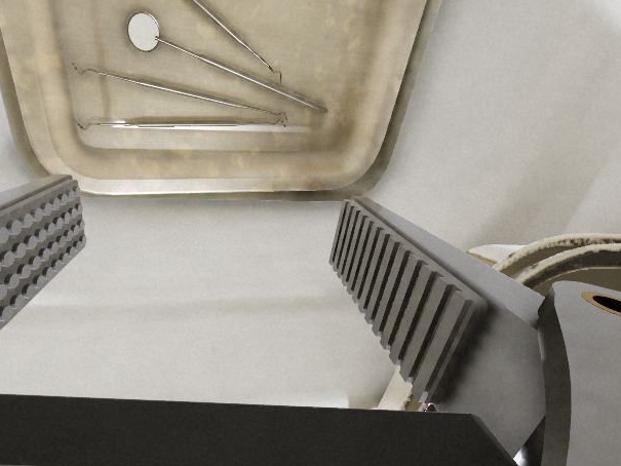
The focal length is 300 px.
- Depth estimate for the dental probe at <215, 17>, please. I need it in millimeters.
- Estimated at 185 mm.
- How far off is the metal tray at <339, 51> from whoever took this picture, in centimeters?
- It's roughly 24.3 cm from the lens.
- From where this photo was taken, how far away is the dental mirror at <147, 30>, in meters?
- Close to 0.168 m.
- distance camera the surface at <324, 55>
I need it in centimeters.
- Somewhere near 23.9 cm.
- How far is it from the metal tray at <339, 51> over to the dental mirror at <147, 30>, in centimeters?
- roughly 13.8 cm
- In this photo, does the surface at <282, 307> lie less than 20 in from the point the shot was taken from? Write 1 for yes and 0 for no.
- 1
